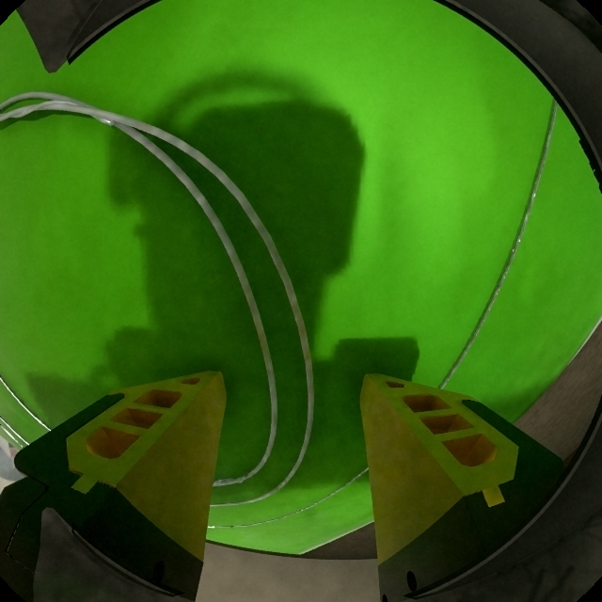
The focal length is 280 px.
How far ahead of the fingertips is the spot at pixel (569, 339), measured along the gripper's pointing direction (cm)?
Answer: about 0.7 cm
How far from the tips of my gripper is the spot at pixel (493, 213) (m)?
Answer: about 0.088 m
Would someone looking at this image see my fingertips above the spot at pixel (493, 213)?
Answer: no
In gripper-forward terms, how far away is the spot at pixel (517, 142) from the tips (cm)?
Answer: about 0.5 cm
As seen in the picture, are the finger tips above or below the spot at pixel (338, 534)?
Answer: above
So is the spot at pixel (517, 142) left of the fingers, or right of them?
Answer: right
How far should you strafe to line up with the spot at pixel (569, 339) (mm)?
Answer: right: 143 mm
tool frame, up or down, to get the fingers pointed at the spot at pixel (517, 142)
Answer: up
